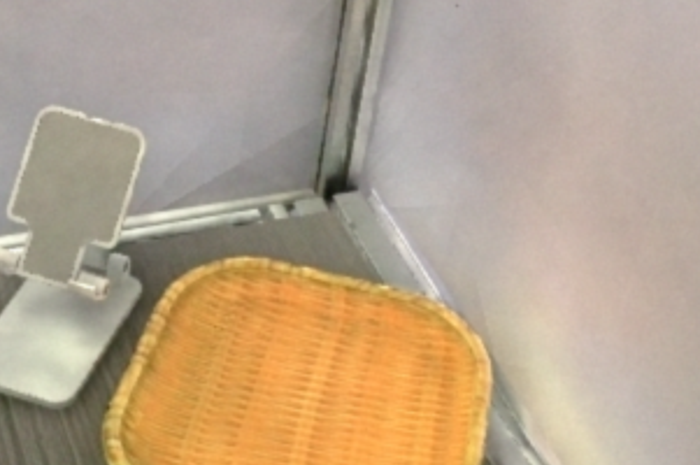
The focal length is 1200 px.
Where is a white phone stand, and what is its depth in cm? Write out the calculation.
Pixel: (63, 284)
Edges: (19, 397), (111, 121)
Size in pixels = sqrt((111 - 19)^2 + (397 - 121)^2) = 291 px
Physical size: about 16.0 cm
Distance from the camera = focal length * physical size / size in pixels = 1200 * 16.0 / 291 = 66.0 cm
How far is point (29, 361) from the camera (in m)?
0.674
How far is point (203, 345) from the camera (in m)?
0.711
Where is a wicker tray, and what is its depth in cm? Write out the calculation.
Pixel: (263, 401)
Edges: (125, 365), (483, 455)
Size in pixels = sqrt((483 - 125)^2 + (455 - 365)^2) = 369 px
Physical size: about 20.1 cm
Distance from the camera = focal length * physical size / size in pixels = 1200 * 20.1 / 369 = 65.4 cm
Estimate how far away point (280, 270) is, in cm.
74.0
